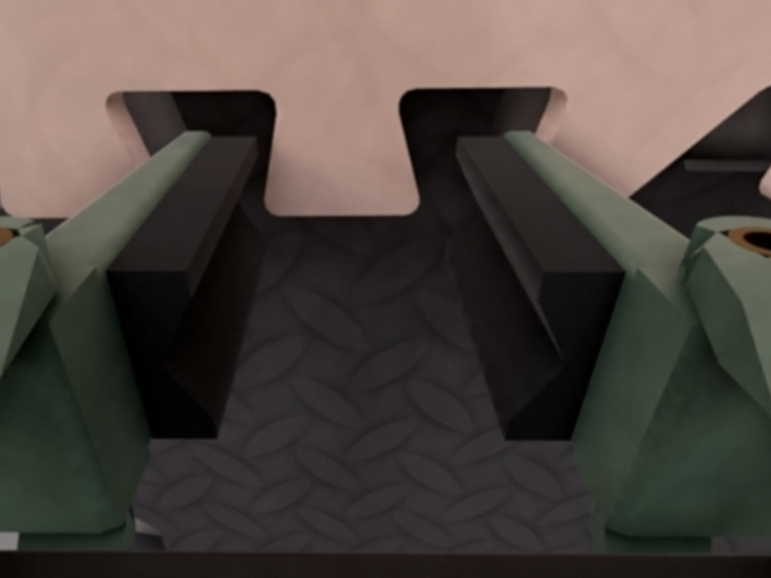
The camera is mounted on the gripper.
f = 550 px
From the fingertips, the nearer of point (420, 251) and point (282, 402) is point (420, 251).
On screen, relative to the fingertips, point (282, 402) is lower.
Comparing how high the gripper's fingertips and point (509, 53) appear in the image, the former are lower.
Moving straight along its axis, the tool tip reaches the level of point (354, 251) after 38 mm.
